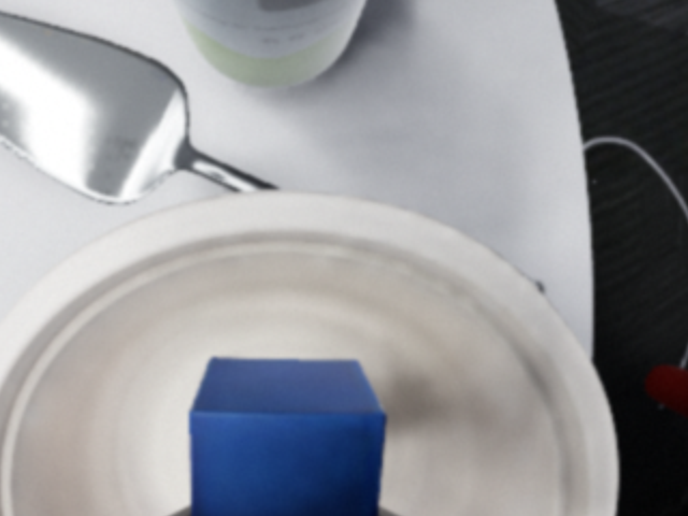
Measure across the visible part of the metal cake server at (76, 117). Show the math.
True size ≈ 4.5 cm
Opposite edges: (47, 176), (113, 43)
Size in pixels = √((113 − 47)² + (176 − 43)²) = 148 px
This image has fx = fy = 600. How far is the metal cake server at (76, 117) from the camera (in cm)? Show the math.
Depth = focal length × true size ÷ size in pixels = 600 × 4.5 ÷ 148 = 18.2 cm
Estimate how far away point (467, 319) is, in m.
0.127
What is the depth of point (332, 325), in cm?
16.7
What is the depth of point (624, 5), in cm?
94.3
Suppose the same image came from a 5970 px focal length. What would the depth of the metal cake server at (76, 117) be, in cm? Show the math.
Depth = focal length × true size ÷ size in pixels = 5970 × 4.5 ÷ 148 = 181.5 cm
